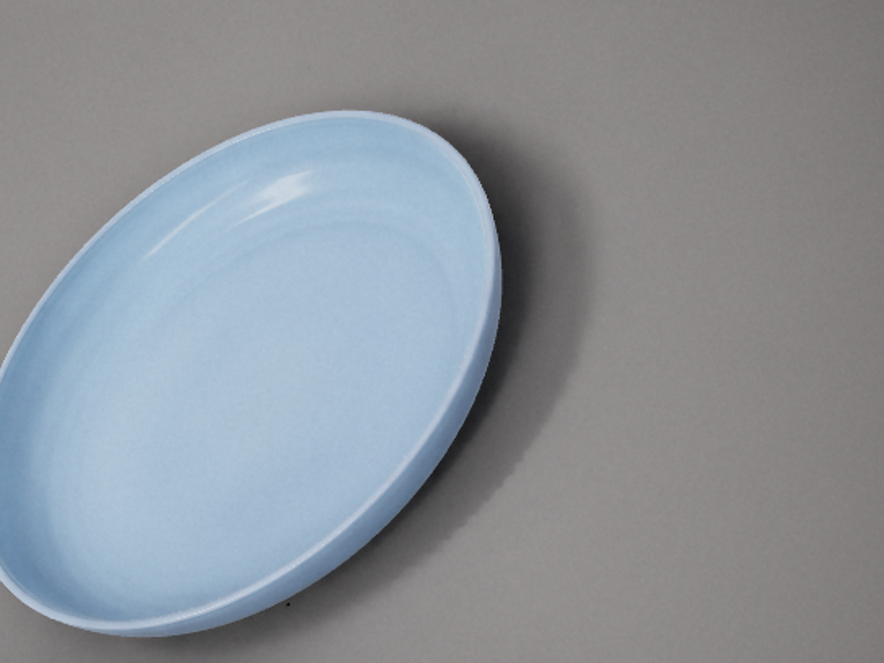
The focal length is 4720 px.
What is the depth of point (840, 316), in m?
1.381
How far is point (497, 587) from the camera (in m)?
1.397
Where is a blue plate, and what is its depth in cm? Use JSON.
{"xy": [231, 287], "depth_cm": 154.2}
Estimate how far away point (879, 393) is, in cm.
135.4
